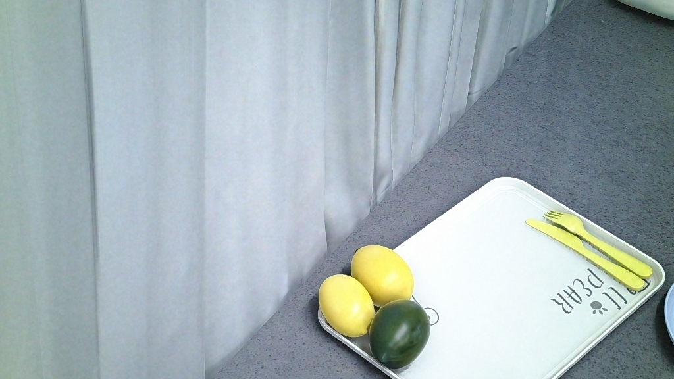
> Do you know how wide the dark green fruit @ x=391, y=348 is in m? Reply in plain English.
About 0.07 metres, judging by the image.
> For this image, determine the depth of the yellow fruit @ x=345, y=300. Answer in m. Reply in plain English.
Looks like 1.59 metres.
